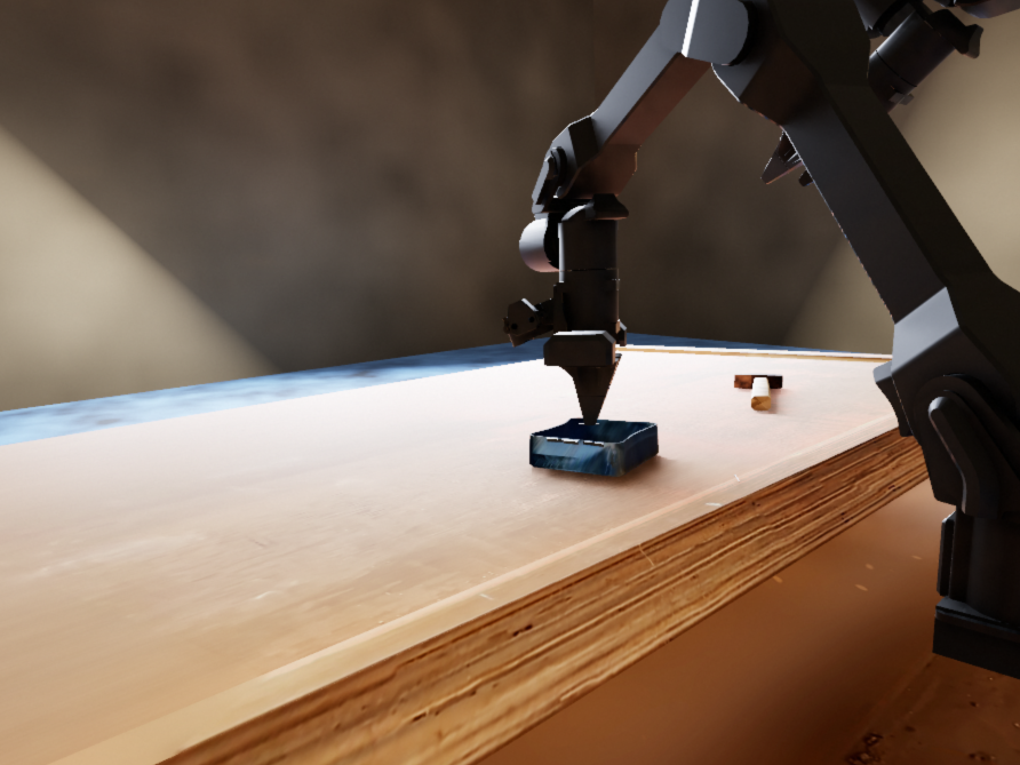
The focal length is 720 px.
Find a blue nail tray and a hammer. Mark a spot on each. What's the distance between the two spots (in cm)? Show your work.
Blue nail tray: at (548, 451), depth ≈ 73.3 cm
Hammer: at (751, 381), depth ≈ 114.2 cm
Offset across the image ≈ 37.7 cm
Depth offset = 114.2 − 73.3 = 40.9 cm
Distance = √(offset across the image² + depth offset²) = √(37.7² + 40.9²) = 55.6 cm
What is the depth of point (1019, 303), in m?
0.35
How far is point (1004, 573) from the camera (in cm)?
33.4
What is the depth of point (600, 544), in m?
0.52
